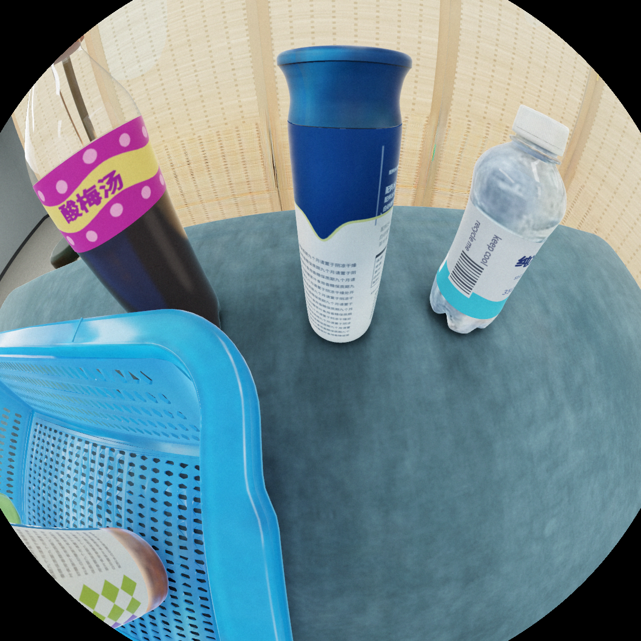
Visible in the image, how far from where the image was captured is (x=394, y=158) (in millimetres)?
82

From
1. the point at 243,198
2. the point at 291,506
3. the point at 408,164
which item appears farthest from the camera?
the point at 243,198

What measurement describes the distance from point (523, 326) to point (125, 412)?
31.2cm

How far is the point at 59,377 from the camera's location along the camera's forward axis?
0.088 meters

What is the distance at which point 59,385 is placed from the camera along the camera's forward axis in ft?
0.317

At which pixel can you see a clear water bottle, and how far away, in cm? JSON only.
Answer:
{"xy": [530, 196], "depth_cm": 8.2}

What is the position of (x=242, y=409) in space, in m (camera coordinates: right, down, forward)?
(-0.020, 0.023, 0.060)

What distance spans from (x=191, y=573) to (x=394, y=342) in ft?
0.722

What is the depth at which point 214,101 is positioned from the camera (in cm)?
51.6

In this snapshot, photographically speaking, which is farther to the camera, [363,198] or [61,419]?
[61,419]

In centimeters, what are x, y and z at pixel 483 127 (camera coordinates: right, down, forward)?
(49.2, -58.3, 50.7)

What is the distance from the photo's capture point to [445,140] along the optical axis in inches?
23.04

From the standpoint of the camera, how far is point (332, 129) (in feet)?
0.222

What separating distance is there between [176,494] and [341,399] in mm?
131

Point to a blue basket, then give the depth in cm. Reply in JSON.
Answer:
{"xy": [184, 362], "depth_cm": 6.7}

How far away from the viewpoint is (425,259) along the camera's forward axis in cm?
23.3

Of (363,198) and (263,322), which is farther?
(263,322)

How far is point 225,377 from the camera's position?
64 millimetres

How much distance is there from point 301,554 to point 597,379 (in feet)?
0.999
